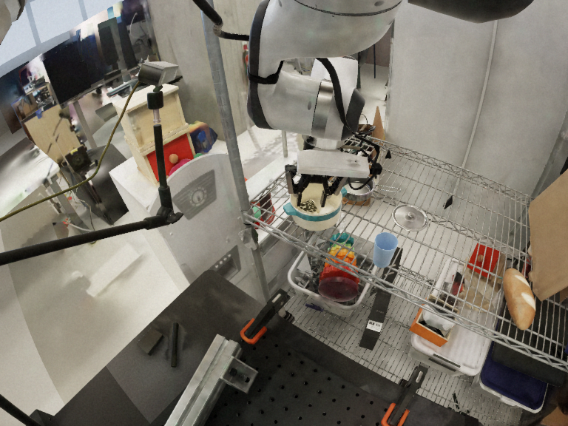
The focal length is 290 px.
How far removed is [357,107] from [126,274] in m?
1.613

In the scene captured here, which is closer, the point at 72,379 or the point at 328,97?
the point at 328,97

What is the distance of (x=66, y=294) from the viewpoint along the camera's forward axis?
4.654ft

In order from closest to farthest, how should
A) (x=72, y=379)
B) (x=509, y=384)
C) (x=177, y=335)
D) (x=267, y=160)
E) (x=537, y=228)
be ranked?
1. (x=177, y=335)
2. (x=537, y=228)
3. (x=509, y=384)
4. (x=72, y=379)
5. (x=267, y=160)

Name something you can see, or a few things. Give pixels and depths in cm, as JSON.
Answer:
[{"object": "blue-lidded bin", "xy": [532, 392], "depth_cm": 59.0}, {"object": "black pen", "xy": [175, 336], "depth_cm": 46.5}]

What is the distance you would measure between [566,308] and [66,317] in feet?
7.109

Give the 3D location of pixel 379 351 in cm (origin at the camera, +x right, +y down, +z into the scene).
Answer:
(41.0, 59.9, 111.6)

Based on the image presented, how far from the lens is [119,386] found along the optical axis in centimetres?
39.9

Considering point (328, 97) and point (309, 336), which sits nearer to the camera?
point (328, 97)

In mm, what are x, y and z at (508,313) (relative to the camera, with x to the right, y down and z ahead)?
(817, 367, 795)

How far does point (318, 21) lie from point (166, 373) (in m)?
0.537

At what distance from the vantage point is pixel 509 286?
1.524ft

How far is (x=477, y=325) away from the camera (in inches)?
17.92

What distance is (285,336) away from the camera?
1.526 ft

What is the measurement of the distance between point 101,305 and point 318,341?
145.6 centimetres

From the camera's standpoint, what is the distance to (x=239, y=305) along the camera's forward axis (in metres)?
0.515

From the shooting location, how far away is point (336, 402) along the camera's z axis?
36.2 centimetres

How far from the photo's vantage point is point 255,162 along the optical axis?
2.227 m
